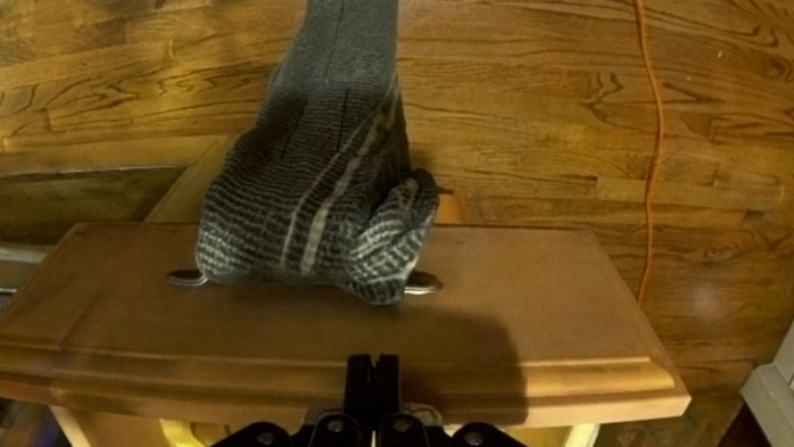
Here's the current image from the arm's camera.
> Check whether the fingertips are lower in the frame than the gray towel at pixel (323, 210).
Yes
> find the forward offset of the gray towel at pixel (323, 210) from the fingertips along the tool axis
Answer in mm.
Roughly 44 mm
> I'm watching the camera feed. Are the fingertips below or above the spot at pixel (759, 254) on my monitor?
Below
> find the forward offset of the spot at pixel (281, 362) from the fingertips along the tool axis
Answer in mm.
Roughly 11 mm
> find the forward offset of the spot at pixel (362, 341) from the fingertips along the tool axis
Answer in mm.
Roughly 23 mm
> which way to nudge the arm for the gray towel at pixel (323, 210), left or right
Left
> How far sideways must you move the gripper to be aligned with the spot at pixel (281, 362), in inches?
Left by 1.4 in
